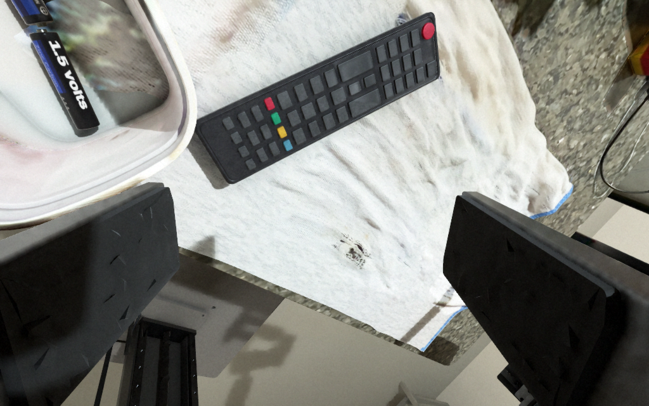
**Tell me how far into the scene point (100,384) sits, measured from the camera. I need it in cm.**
59.3 centimetres

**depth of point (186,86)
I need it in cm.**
10.3 centimetres

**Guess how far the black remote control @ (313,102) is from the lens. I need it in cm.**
18.3 centimetres

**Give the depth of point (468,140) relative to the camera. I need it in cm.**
28.0 centimetres

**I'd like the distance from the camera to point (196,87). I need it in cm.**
16.9 centimetres

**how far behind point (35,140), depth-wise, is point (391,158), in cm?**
10.8 centimetres

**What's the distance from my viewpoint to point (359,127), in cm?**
22.8 centimetres

